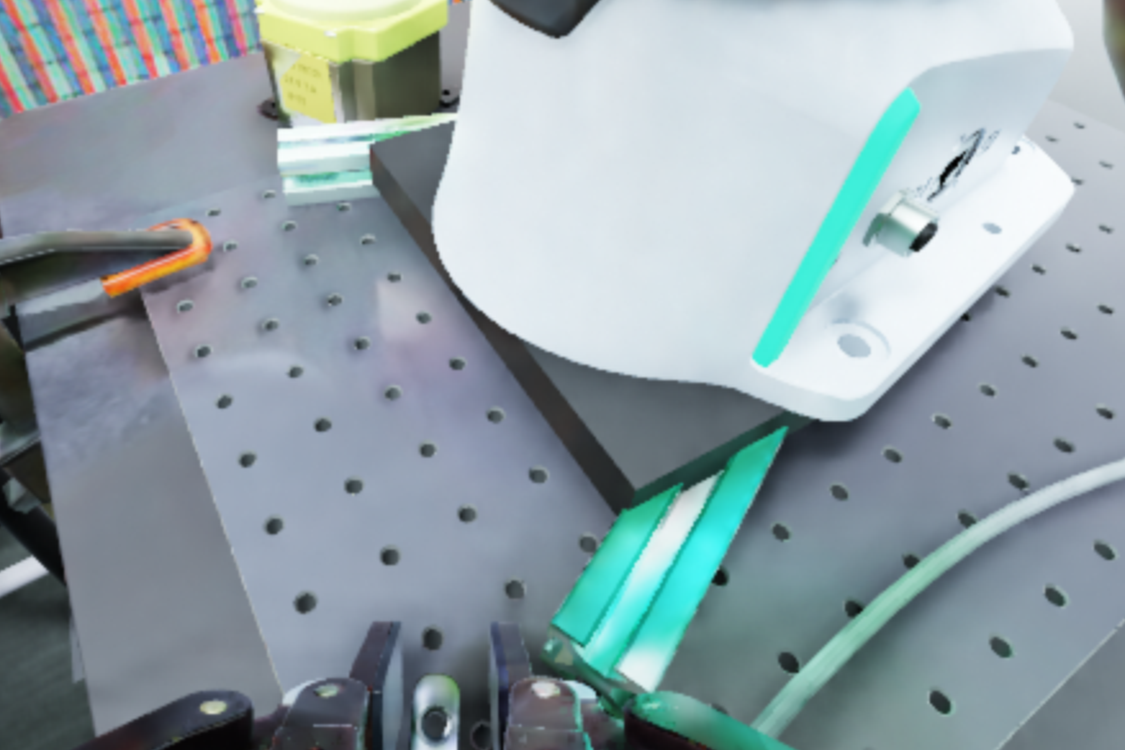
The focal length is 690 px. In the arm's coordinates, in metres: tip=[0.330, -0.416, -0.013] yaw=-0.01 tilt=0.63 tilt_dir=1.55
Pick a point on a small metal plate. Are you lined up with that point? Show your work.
Small metal plate: at (435, 694)
Spot straight below the gripper: (444, 682)
Gap right in the picture ≈ -0.002 m
Gap up in the picture ≈ -0.003 m
Picture right, in the arm's axes = (cos(yaw), sin(yaw)) = (cos(-0.01), sin(-0.01)) = (1.000, -0.010)
Picture up, in the arm's axes = (-sin(yaw), cos(yaw)) = (0.010, 1.000)
Move = gap right × picture right + gap up × picture up = -0.002 × (1.000, -0.010) + (-0.003) × (0.010, 1.000) = (-0.002, -0.003) m
Goal = tip + move = (0.330, -0.416) + (-0.002, -0.003) = (0.328, -0.419) m
Distance to move = √((-0.002)² + (-0.003)²) = 0.004 m
Lined up (within 0.02 m)? 0.004 < 0.02, so yes
